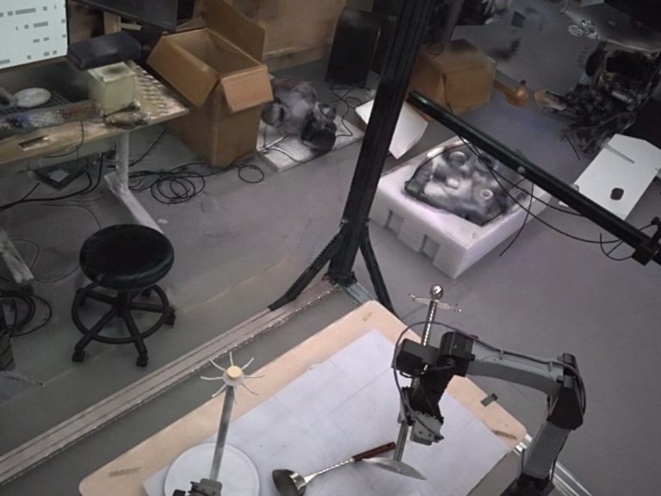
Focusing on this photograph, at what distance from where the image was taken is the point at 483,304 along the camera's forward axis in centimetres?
304.7

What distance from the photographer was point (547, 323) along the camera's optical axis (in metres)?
3.042

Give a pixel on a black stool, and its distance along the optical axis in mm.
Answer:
(117,257), 2186 mm

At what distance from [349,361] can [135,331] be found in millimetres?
974

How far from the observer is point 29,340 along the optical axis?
94.57 inches

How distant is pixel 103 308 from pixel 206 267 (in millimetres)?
476

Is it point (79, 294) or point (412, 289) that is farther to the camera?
point (412, 289)

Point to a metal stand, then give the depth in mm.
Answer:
[387,462], 1426 mm

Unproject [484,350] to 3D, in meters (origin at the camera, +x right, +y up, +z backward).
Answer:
(0.308, -0.206, -1.305)

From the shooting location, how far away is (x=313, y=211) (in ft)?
10.826

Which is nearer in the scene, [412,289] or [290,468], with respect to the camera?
[290,468]

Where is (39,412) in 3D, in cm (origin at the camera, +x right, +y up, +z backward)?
(-98.5, -55.7, -220.1)

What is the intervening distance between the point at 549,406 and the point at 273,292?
64.48 inches

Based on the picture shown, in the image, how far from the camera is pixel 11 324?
8.000 ft

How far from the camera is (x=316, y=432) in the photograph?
63.60 inches

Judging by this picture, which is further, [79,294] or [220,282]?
[220,282]

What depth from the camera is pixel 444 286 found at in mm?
3085

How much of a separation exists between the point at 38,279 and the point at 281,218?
113.5 cm

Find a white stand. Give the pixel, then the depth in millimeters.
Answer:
(225,462), 1496 millimeters

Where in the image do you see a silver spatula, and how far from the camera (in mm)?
(287, 480), 1494 mm

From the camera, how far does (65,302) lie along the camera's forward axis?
256.3 centimetres
